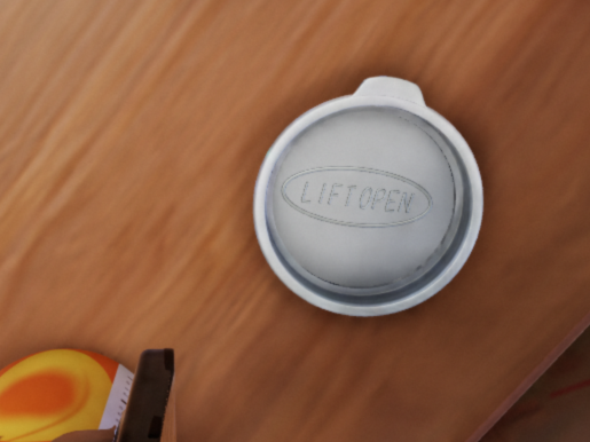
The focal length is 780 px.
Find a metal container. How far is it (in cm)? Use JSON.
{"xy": [372, 195], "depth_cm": 23.0}
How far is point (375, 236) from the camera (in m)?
0.233
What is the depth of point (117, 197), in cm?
23.3
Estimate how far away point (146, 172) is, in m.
0.231
